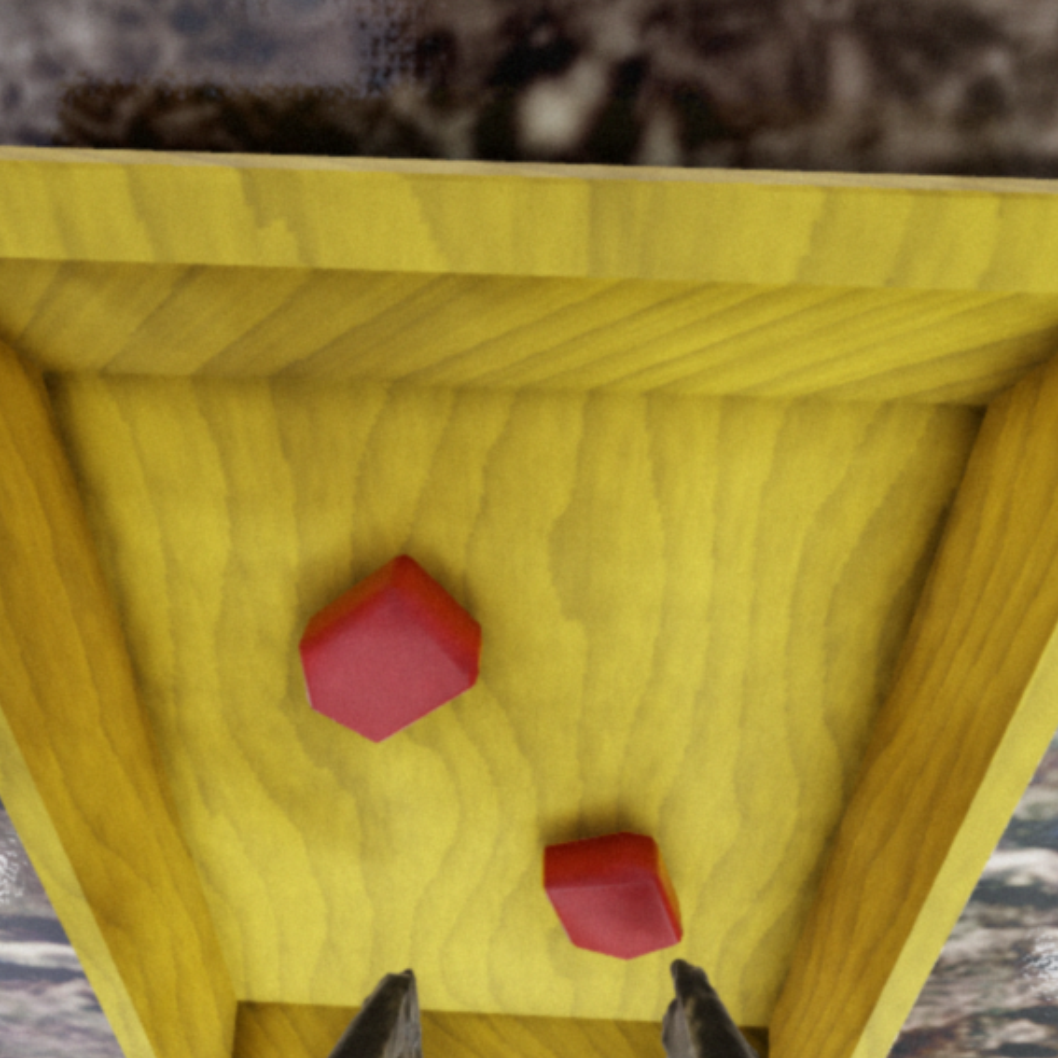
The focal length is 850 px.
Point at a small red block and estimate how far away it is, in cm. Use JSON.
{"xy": [612, 900], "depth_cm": 10.0}
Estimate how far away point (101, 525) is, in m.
0.081
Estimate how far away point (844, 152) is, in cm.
6.5
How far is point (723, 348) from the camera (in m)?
0.063
